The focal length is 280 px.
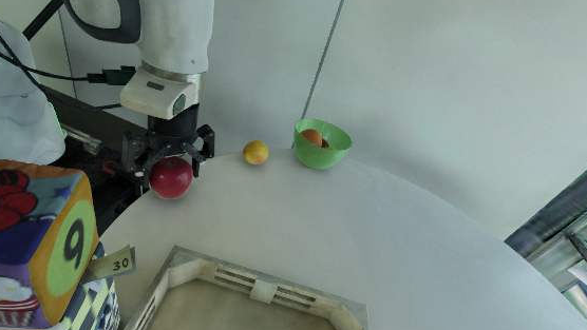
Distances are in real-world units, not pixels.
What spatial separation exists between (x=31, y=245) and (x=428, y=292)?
1.866ft

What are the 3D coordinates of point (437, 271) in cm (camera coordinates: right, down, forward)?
(28.3, 21.4, 56.4)

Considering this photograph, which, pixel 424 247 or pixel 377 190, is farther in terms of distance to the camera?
pixel 377 190

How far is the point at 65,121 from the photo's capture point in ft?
2.317

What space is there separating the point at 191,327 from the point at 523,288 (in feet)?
2.165

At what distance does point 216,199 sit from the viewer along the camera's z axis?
1.778 feet

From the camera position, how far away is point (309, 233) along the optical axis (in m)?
0.544

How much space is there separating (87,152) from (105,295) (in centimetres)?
49.9

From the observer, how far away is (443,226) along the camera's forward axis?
0.700 metres

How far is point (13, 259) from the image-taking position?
12.9cm

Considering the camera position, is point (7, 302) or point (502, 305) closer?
point (7, 302)

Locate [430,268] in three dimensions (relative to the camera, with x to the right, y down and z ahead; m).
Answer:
(0.269, 0.208, 0.566)

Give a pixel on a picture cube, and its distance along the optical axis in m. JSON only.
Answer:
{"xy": [36, 235], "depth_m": 0.141}

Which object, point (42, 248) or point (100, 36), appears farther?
point (100, 36)

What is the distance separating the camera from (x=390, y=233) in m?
0.616

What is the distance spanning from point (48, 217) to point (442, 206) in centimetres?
82.9

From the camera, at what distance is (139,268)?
0.383m

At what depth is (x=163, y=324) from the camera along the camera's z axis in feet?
1.079

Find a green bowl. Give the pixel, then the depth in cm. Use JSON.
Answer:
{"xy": [309, 152], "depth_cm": 68.1}
